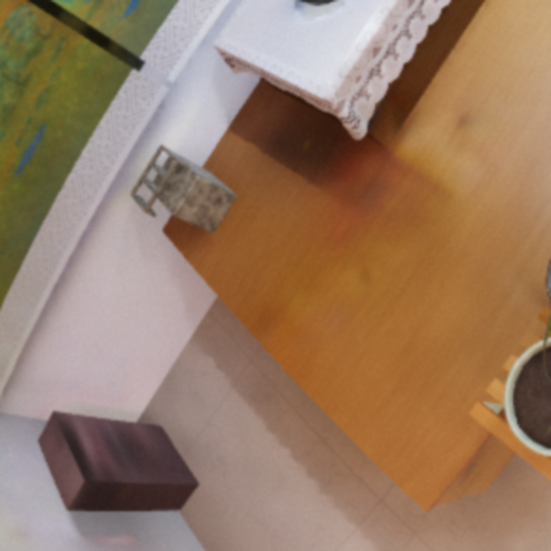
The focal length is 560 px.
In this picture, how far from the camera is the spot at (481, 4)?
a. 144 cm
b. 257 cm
a
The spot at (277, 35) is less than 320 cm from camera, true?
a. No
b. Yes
b
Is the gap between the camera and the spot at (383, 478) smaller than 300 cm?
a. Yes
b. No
a
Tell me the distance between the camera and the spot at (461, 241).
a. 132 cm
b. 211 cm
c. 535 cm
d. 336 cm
a
